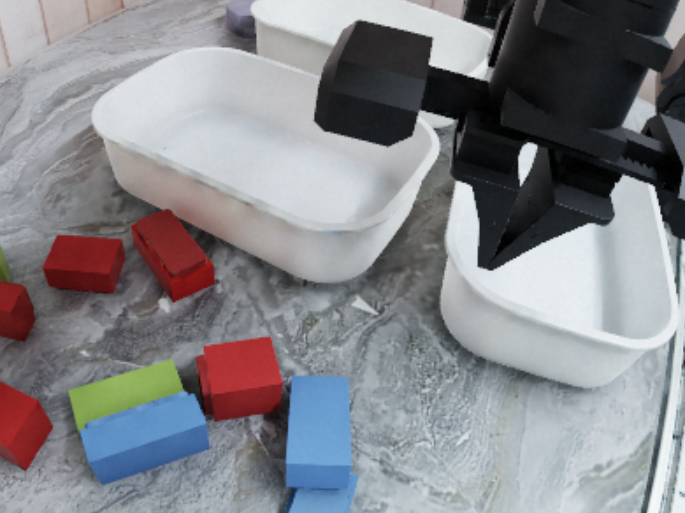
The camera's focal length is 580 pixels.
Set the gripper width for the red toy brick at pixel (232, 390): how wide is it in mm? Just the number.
43

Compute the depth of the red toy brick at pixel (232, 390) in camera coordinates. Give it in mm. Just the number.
304

